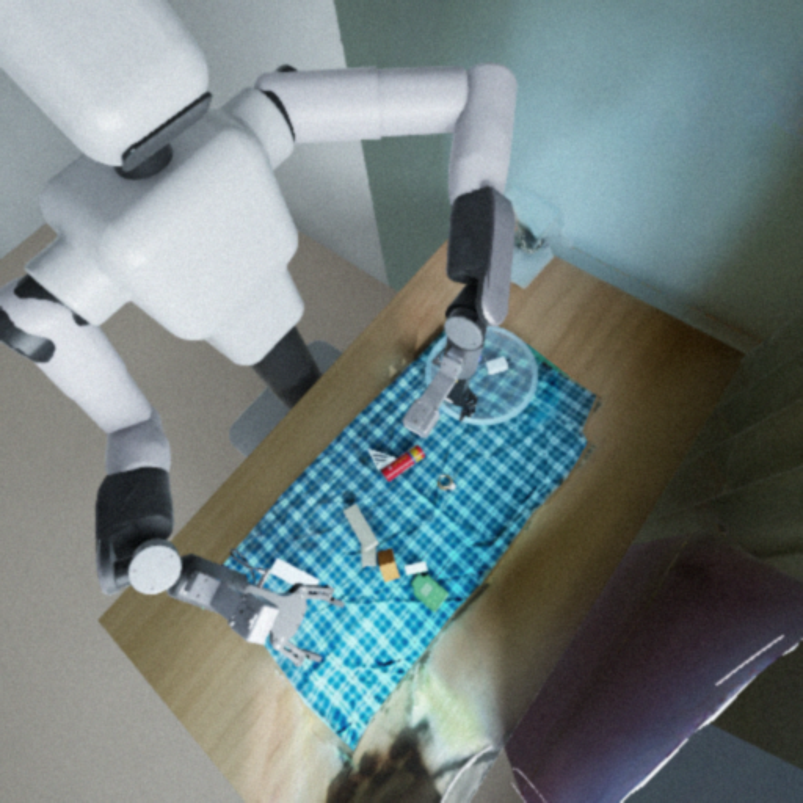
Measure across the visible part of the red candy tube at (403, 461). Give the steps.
Physical size ≈ 8.8 cm
Endpoints: (384, 476), (421, 449)
Apparent size = √((421 − 384)² + (476 − 449)²) = 46 px
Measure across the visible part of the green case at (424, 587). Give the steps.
Physical size ≈ 6.3 cm
Endpoints: (414, 578), (442, 603)
Apparent size = √((442 − 414)² + (603 − 578)²) = 38 px
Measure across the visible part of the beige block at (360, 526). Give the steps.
Physical size ≈ 8.8 cm
Endpoints: (349, 507), (372, 547)
Apparent size = √((372 − 349)² + (547 − 507)²) = 46 px
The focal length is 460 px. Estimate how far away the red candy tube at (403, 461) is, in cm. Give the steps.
Distance = focal length × physical size ÷ apparent size = 460 × 8.8 ÷ 46 = 88.0 cm
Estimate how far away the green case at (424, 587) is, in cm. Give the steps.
Distance = focal length × physical size ÷ apparent size = 460 × 6.3 ÷ 38 = 76.3 cm
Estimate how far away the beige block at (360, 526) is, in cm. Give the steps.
Distance = focal length × physical size ÷ apparent size = 460 × 8.8 ÷ 46 = 88.0 cm
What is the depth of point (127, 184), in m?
0.544
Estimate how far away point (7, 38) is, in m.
0.372
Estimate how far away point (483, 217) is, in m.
0.623
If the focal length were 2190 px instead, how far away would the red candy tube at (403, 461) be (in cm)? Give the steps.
Distance = focal length × physical size ÷ apparent size = 2190 × 8.8 ÷ 46 = 419.0 cm
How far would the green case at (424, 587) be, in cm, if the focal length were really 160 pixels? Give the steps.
Distance = focal length × physical size ÷ apparent size = 160 × 6.3 ÷ 38 = 26.5 cm
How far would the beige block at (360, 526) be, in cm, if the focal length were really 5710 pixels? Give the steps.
Distance = focal length × physical size ÷ apparent size = 5710 × 8.8 ÷ 46 = 1092.3 cm
